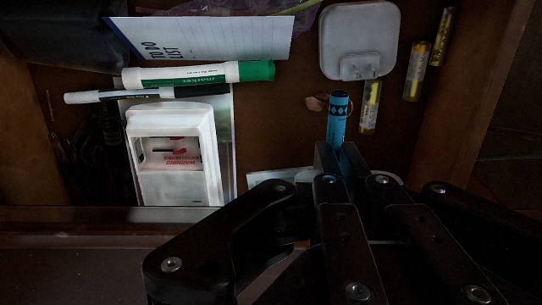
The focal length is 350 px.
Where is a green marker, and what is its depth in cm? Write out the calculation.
Location: (146, 79)
Edge pixels: (122, 79), (238, 71)
Size in pixels = √((238 − 122)² + (79 − 71)²) = 116 px
Physical size ≈ 9.2 cm
Distance = focal length × physical size ÷ size in pixels = 350 × 9.2 ÷ 116 = 27.8 cm
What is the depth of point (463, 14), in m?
0.26
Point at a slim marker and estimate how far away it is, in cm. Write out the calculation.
Location: (162, 91)
Edge pixels: (63, 97), (173, 91)
Size in pixels = √((173 − 63)² + (97 − 91)²) = 110 px
Physical size ≈ 8.9 cm
Distance = focal length × physical size ÷ size in pixels = 350 × 8.9 ÷ 110 = 28.3 cm
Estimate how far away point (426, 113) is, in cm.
31.7
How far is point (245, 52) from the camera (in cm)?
27.8
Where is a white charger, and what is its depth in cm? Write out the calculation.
Location: (349, 34)
Edge pixels: (318, 40), (397, 40)
Size in pixels = 397 − 318 = 79 px
Physical size ≈ 6.1 cm
Distance = focal length × physical size ÷ size in pixels = 350 × 6.1 ÷ 79 = 27.0 cm
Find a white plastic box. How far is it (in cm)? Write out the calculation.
Location: (158, 145)
Edge pixels: (133, 160), (217, 150)
Size in pixels = √((217 − 133)² + (160 − 150)²) = 85 px
Physical size ≈ 7.0 cm
Distance = focal length × physical size ÷ size in pixels = 350 × 7.0 ÷ 85 = 28.8 cm
